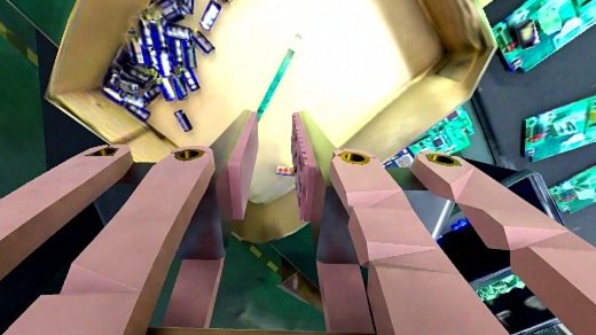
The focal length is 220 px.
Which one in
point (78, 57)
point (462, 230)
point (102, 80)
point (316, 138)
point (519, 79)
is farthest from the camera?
point (462, 230)

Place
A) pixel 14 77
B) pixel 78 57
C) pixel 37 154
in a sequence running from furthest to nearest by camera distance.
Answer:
pixel 37 154
pixel 14 77
pixel 78 57

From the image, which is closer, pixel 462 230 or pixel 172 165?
pixel 172 165

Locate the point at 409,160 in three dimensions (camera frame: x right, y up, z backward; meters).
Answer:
(0.094, 0.007, -0.205)

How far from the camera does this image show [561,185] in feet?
0.794

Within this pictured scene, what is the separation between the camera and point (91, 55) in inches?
5.07

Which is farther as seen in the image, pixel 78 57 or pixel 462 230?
pixel 462 230

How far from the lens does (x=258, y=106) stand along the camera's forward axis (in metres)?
0.181

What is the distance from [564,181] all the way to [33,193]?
359 mm

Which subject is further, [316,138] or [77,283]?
[316,138]

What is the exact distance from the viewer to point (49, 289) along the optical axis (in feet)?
0.884

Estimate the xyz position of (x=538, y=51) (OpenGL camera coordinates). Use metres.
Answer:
(0.170, 0.085, -0.180)

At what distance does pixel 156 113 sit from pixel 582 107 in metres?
0.351

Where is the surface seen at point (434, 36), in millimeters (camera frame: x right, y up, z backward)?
(96, 96, -171)

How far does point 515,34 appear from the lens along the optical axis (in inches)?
6.82

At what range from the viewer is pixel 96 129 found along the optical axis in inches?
5.28

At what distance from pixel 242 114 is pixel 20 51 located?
123.2 cm

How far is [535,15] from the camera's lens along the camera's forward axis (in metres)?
0.169

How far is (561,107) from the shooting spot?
0.204 meters

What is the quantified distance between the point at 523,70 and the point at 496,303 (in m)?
0.271

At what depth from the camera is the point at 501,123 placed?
209 millimetres

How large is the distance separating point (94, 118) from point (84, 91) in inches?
1.06

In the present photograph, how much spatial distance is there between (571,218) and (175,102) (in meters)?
0.416
